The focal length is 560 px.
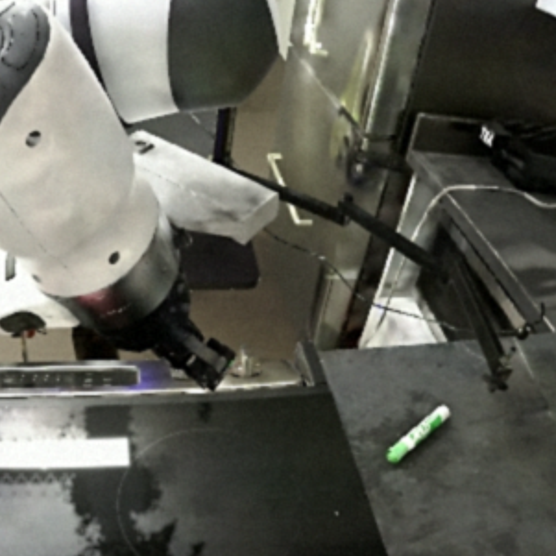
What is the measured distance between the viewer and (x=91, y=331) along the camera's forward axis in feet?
3.295

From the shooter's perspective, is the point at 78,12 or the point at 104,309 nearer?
the point at 78,12

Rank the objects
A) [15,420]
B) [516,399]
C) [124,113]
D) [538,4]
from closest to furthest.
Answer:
[124,113], [15,420], [516,399], [538,4]

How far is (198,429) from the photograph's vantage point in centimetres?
65.8

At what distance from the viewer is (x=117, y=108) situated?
284 millimetres

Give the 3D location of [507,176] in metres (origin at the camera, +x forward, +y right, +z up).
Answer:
(1.397, 0.614, 0.274)

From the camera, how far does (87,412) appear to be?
2.134ft

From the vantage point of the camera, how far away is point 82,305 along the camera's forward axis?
291 mm

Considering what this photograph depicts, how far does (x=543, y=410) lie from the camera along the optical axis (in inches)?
29.87

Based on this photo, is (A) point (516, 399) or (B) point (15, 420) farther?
(A) point (516, 399)

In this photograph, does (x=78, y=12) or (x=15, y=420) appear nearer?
(x=78, y=12)

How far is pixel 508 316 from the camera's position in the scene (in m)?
1.245

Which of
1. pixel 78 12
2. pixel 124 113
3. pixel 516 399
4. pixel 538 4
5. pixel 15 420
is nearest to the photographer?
pixel 78 12

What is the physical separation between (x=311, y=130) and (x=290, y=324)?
778 mm

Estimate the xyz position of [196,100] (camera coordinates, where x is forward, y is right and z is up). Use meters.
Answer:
(0.289, -0.044, 0.096)

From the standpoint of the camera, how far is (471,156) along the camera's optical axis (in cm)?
147.9

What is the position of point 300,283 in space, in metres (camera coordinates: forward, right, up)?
(2.010, 0.080, -0.020)

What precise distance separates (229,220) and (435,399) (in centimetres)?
52.4

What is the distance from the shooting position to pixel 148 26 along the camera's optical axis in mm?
254

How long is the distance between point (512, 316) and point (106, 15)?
1189 millimetres

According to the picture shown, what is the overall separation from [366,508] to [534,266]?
2.303 ft

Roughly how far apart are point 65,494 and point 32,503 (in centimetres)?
4.0

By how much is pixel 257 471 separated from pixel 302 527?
8.6 centimetres
